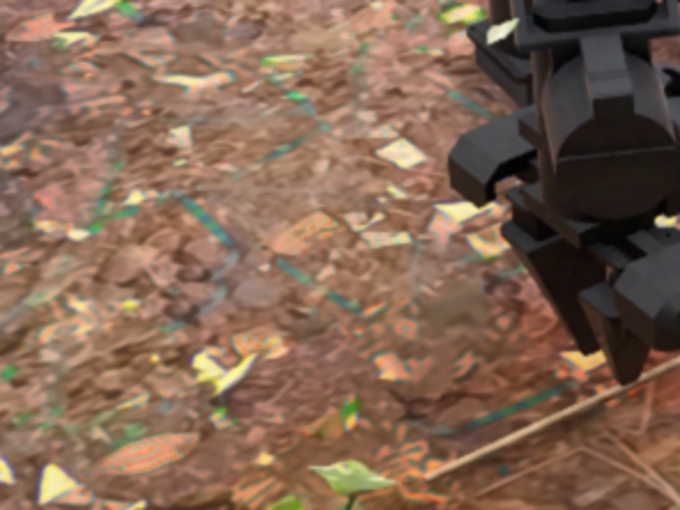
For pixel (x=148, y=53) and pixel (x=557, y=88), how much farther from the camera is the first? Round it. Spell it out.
Forty-eight centimetres
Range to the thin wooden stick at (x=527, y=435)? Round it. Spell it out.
Two hundred sixty-one centimetres
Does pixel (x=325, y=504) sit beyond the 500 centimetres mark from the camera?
No
